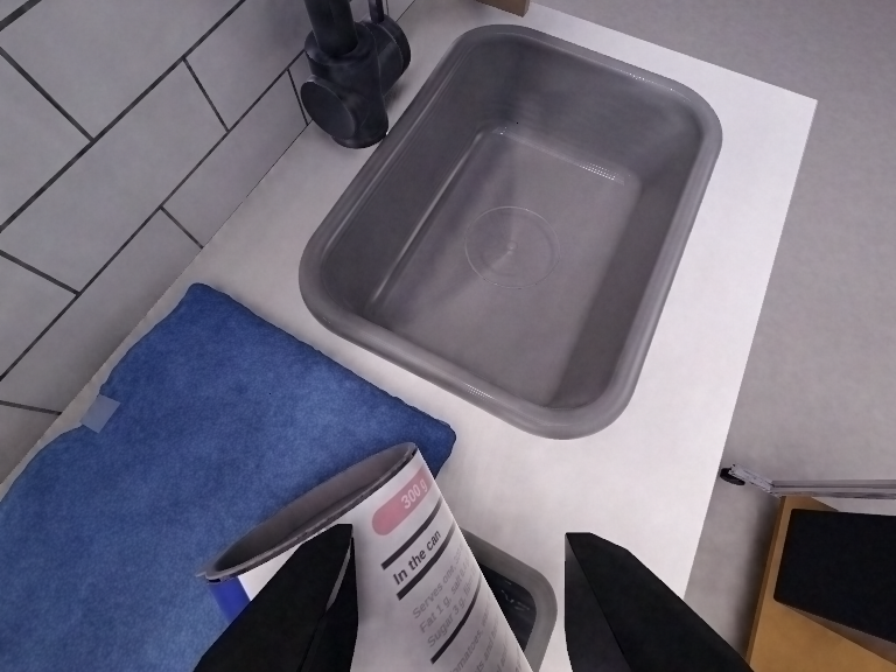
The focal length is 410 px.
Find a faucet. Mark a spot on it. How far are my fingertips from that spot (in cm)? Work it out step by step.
Where the fingertips would meet: at (462, 572), depth: about 8.8 cm
Faucet: at (326, 23), depth: about 18.2 cm
Forward = object depth - fingertip depth = 18.2 - 8.8 = 9.4 cm
Right of the fingertips: about -5.8 cm
Down from the fingertips: about -19.2 cm
Straight-line distance = sqrt(forward^2 + right^2 + down^2) = sqrt(9.4^2 + (-5.8)^2 + (-19.2)^2) = 22.2 cm
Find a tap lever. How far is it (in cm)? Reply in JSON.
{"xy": [377, 12], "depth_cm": 21.3}
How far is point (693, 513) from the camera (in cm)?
17.5
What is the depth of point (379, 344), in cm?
19.2
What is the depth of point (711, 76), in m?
0.267
